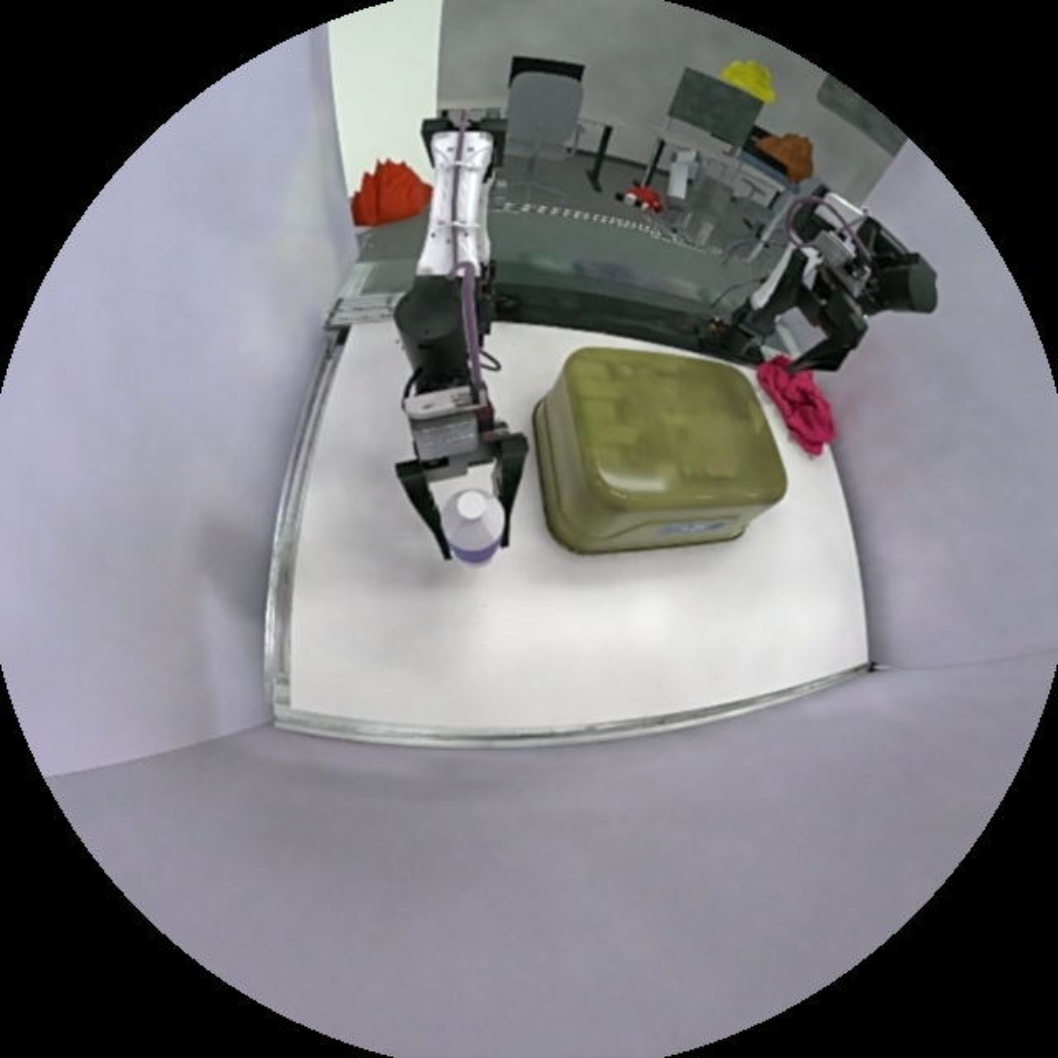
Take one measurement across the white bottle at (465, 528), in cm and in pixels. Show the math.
Actual size ≈ 4.7 cm
Edges: (443, 528), (504, 528)
Apparent size = 504 - 443 = 61 px
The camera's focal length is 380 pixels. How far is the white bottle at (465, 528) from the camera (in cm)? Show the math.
Distance = focal length · actual size / apparent size = 380 · 4.7 / 61 = 29.3 cm
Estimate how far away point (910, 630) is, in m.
0.480
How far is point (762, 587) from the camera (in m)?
0.575
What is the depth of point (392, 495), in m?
0.537
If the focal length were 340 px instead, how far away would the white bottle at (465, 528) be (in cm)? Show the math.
Distance = focal length · actual size / apparent size = 340 · 4.7 / 61 = 26.2 cm
